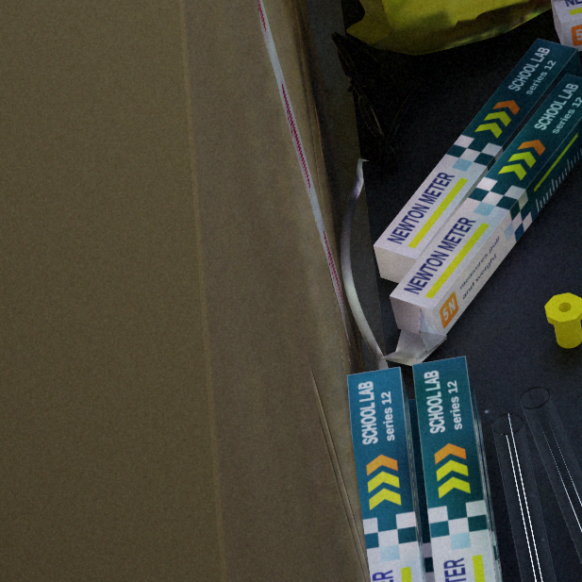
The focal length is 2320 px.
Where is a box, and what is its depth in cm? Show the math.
Location: (462, 458)
Edges: (423, 476), (482, 468)
Span in the image = sqrt((482 - 423)**2 + (476 - 468)**2) = 60 px
True span ~ 3.3 cm
Depth = focal length * true span / span in the image = 2320 * 3.3 / 60 = 127.6 cm
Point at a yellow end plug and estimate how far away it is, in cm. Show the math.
Location: (562, 306)
Edges: (560, 294), (575, 346)
Span in the image = sqrt((575 - 560)**2 + (346 - 294)**2) = 54 px
True span ~ 3.4 cm
Depth = focal length * true span / span in the image = 2320 * 3.4 / 54 = 146.1 cm
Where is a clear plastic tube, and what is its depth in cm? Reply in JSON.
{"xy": [511, 437], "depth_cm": 134.6}
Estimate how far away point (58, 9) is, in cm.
87.4
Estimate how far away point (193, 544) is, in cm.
67.9
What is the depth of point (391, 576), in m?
1.238
